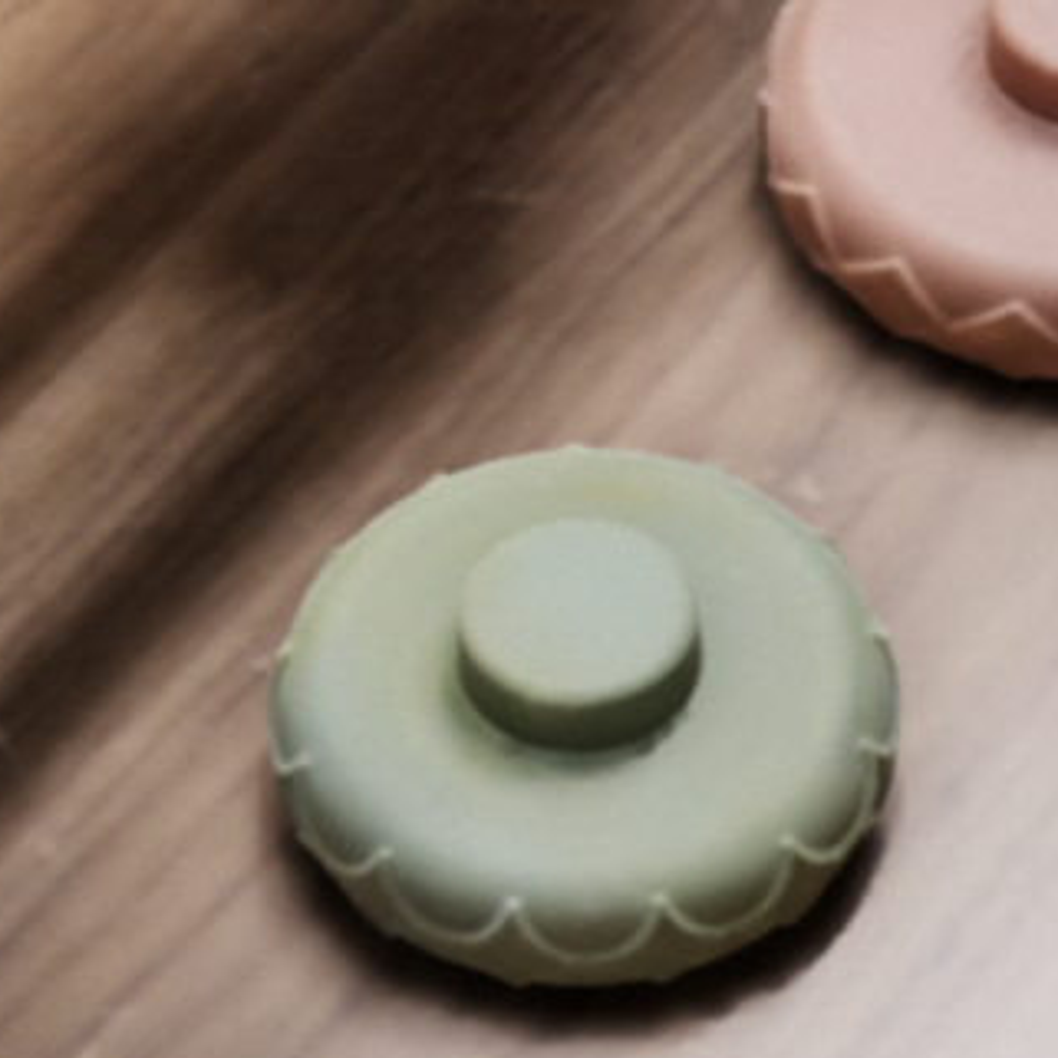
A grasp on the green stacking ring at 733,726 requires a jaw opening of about 0.065 metres.
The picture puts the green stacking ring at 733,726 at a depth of 0.596 metres.
